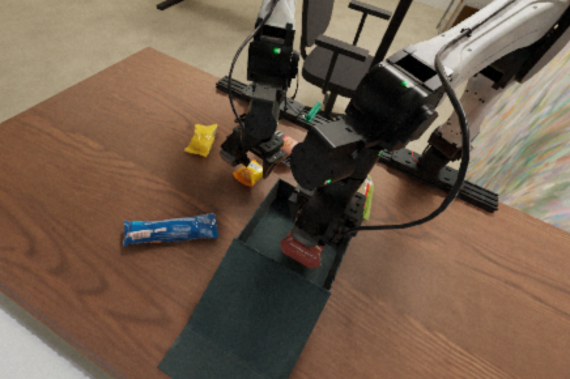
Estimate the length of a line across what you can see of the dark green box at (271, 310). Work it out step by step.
True size ≈ 20.1 cm
Endpoints: (213, 275), (310, 334)
Apparent size = √((310 - 213)² + (334 - 275)²) = 114 px
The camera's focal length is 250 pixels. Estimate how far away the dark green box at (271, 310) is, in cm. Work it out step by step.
Distance = focal length × true size / apparent size = 250 × 20.1 / 114 = 44.1 cm
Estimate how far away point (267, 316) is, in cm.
43.4
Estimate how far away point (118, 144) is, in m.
0.656
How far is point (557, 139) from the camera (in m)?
1.093
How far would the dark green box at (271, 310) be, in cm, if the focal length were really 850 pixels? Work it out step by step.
Distance = focal length × true size / apparent size = 850 × 20.1 / 114 = 149.9 cm
